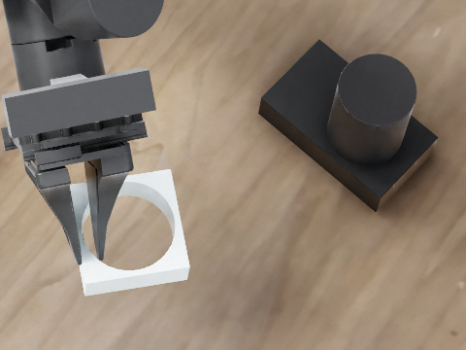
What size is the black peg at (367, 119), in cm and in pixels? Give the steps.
Real size ≈ 11.9 cm
Opposite edges: (298, 61), (421, 164)
Size in the image = √((421 − 298)² + (164 − 61)²) = 160 px
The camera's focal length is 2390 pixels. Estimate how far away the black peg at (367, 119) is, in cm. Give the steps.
Depth = focal length × real size / size in the image = 2390 × 11.9 / 160 = 177.8 cm
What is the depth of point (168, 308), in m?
1.727
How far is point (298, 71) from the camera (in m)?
1.769
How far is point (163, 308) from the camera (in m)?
1.727
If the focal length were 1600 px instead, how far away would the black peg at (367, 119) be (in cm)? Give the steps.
Depth = focal length × real size / size in the image = 1600 × 11.9 / 160 = 119.0 cm
